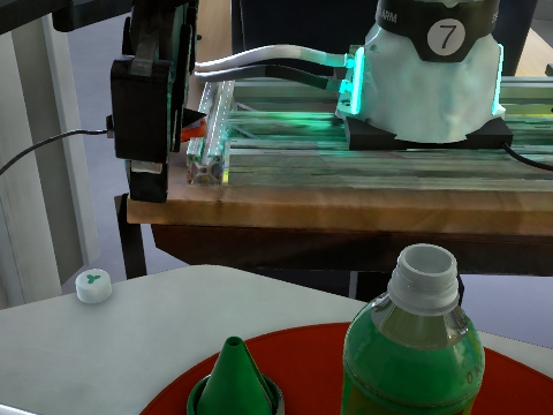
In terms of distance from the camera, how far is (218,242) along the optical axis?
73.3cm

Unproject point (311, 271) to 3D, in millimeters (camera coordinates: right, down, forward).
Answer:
(75, 136, 1449)

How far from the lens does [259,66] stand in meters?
0.732

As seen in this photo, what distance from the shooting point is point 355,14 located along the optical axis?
3.023 ft

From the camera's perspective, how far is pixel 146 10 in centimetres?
32.4

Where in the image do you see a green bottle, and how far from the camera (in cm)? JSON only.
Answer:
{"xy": [431, 348], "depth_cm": 30.9}

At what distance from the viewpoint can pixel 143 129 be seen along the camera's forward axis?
0.332 m

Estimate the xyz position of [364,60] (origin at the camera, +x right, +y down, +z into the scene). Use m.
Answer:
(0.093, -0.155, 0.721)

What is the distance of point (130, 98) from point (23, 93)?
1238 mm

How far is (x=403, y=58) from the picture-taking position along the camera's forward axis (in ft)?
2.262

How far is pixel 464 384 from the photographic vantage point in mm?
314

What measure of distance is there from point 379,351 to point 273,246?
421mm

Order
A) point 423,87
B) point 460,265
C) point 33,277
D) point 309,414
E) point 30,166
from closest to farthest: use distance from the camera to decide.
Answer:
1. point 309,414
2. point 423,87
3. point 460,265
4. point 30,166
5. point 33,277

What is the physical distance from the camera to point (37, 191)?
1.523m

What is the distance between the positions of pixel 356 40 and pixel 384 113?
0.843ft

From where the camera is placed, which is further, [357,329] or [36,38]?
[36,38]

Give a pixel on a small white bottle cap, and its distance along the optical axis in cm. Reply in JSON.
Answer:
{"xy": [92, 281], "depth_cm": 59.8}

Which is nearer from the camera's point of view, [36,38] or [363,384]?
[363,384]

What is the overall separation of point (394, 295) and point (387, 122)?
0.432m
